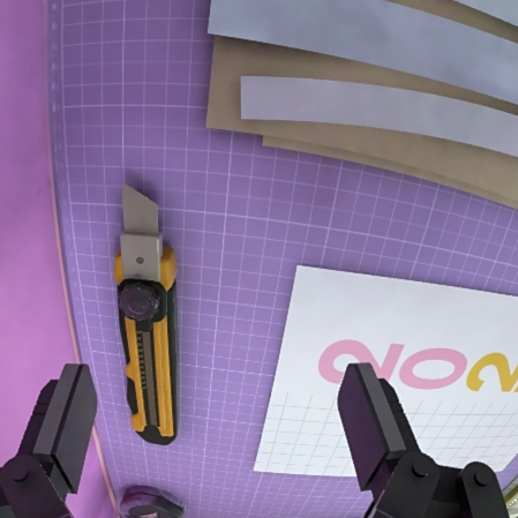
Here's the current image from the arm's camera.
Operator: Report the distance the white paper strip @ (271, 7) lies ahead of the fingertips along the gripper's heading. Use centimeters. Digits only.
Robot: 6.5
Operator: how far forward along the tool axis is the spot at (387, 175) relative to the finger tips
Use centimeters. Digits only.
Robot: 6.9
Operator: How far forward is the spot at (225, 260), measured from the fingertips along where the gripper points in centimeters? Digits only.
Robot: 7.8
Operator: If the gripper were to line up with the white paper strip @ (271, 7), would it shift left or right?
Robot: right
